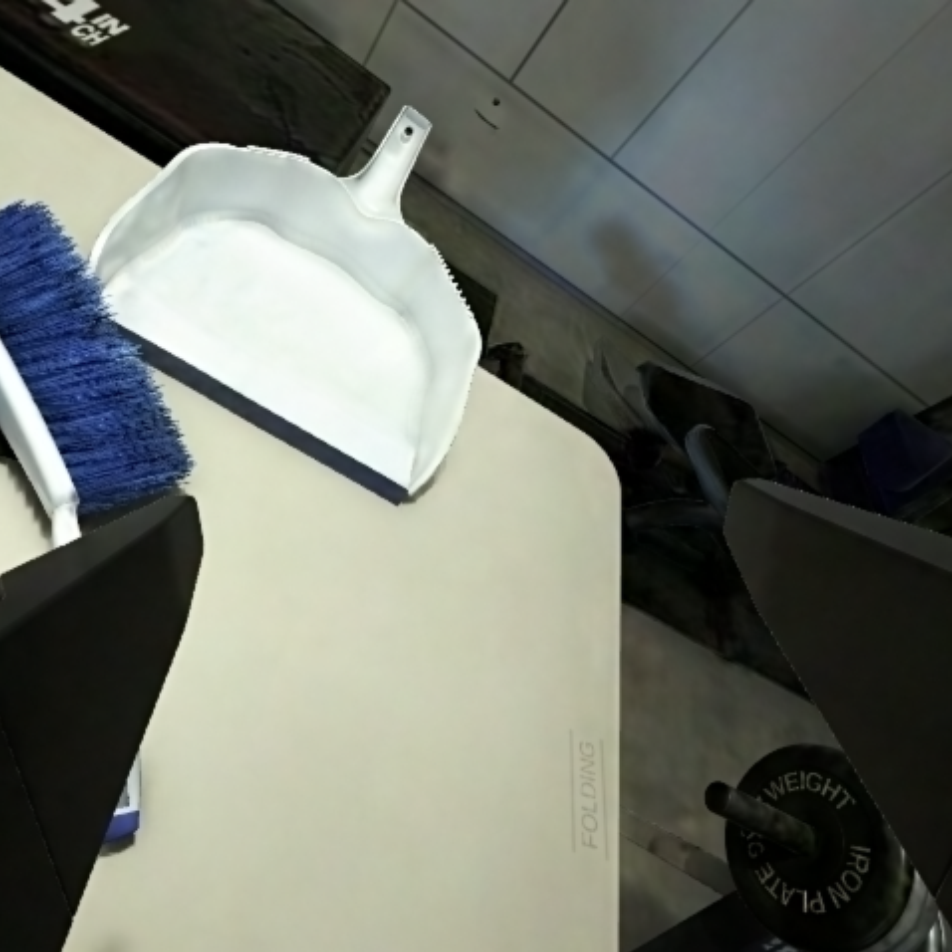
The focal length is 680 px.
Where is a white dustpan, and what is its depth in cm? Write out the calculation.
Position in the image: (269, 323)
Edge pixels: (163, 169), (479, 350)
Span in pixels = sqrt((479 - 163)^2 + (350 - 169)^2) = 364 px
Physical span ≈ 24.7 cm
Depth = focal length * physical span / span in pixels = 680 * 24.7 / 364 = 46.1 cm
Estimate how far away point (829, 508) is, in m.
0.092
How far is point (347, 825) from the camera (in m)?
0.338
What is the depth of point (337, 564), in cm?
41.0
